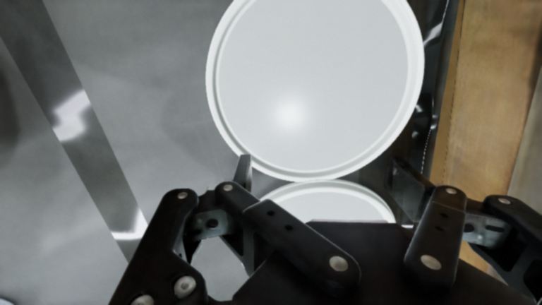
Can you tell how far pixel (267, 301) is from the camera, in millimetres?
62mm
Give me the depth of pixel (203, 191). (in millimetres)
170mm
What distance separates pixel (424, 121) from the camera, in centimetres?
14.5cm
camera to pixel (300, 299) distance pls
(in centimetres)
6.2cm
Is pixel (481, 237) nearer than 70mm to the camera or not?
No
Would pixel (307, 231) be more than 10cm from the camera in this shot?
No
